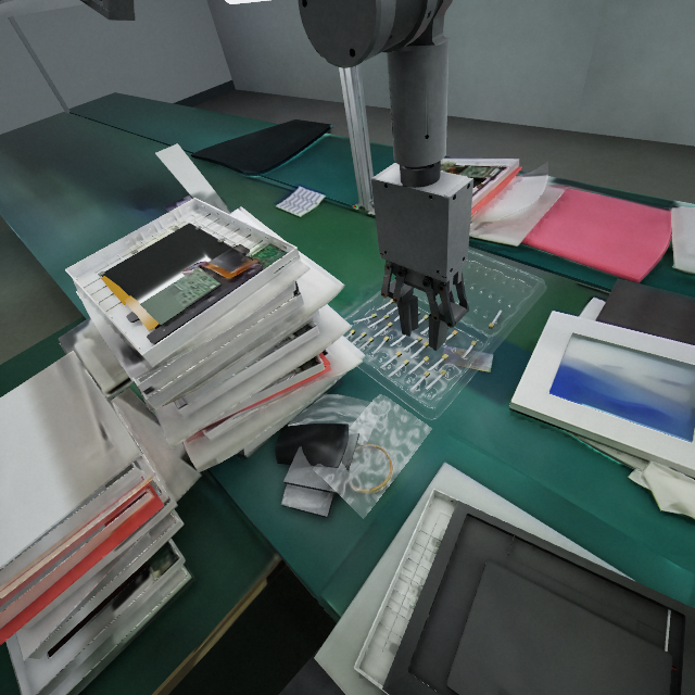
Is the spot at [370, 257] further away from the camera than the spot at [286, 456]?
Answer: yes
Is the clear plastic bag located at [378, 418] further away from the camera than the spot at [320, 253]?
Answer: no
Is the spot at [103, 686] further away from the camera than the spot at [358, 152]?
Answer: no
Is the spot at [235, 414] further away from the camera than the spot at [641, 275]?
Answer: no
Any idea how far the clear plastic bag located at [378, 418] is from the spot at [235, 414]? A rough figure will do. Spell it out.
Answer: twenty-six centimetres
